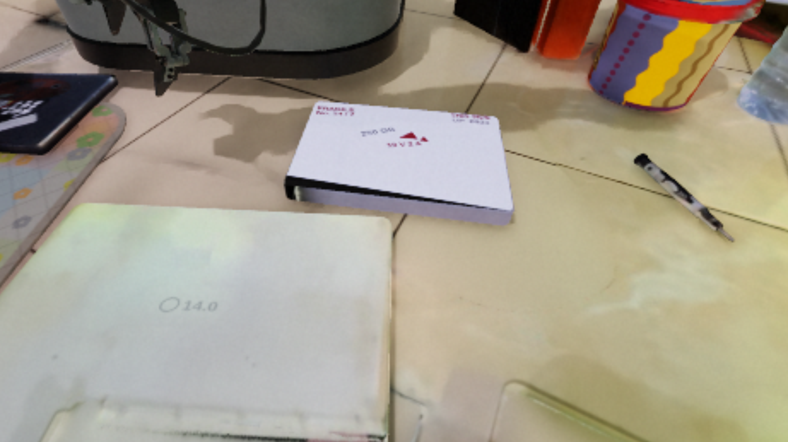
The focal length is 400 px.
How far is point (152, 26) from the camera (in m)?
0.385
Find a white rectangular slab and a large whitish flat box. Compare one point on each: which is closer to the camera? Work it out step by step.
White rectangular slab: at (356, 164), depth ≈ 49.6 cm
Large whitish flat box: at (161, 299), depth ≈ 36.6 cm
Compare the depths: 36.6 < 49.6
Closer to the camera: large whitish flat box
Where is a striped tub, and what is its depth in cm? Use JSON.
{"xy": [672, 45], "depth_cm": 54.7}
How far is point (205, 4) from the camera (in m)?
0.554
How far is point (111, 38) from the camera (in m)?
0.610
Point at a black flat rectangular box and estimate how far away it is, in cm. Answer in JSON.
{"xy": [45, 104], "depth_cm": 61.2}
